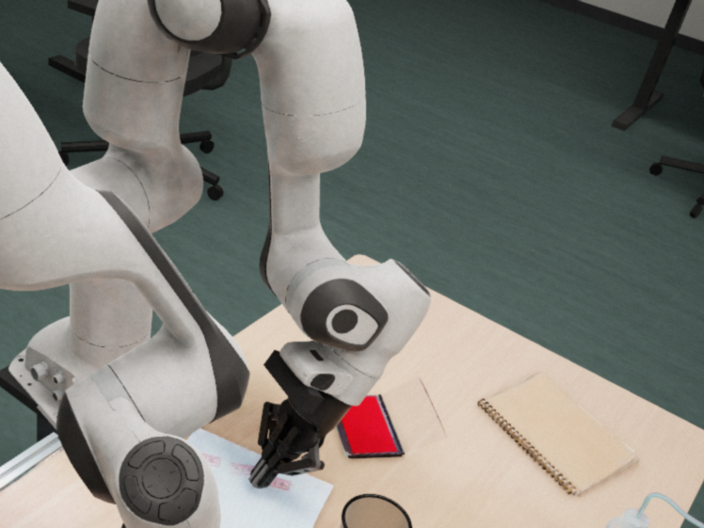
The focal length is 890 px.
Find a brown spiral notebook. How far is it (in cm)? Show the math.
Position in the image: (595, 456)
Edges: (512, 384), (607, 478)
Apparent size = √((607 - 512)² + (478 - 384)²) = 134 px
Physical size ≈ 20.9 cm
Depth = focal length × physical size / apparent size = 890 × 20.9 / 134 = 138.8 cm
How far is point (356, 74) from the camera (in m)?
0.899
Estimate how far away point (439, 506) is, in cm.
123.1
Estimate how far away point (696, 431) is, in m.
1.444
